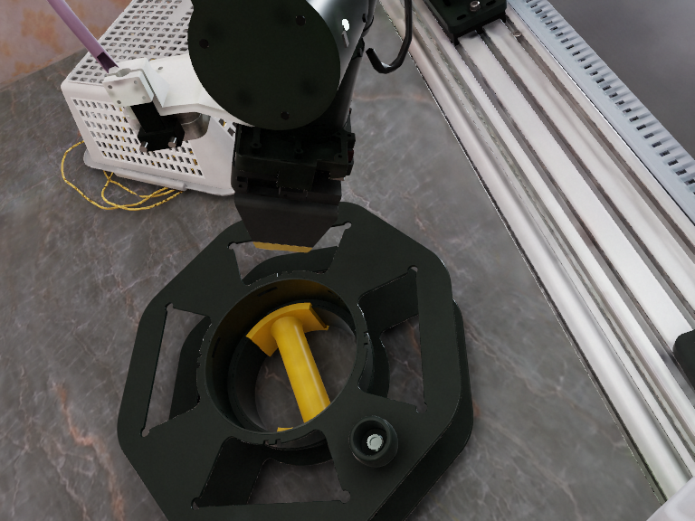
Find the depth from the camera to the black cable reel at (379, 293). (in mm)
489

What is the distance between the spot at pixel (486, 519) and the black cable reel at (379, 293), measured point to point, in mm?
193

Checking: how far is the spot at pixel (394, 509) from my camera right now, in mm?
396

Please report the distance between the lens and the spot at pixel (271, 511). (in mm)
356

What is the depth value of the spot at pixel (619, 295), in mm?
436

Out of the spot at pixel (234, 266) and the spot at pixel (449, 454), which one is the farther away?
spot at pixel (234, 266)

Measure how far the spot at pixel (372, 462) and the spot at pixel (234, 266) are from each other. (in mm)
210

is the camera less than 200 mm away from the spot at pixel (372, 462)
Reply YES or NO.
NO

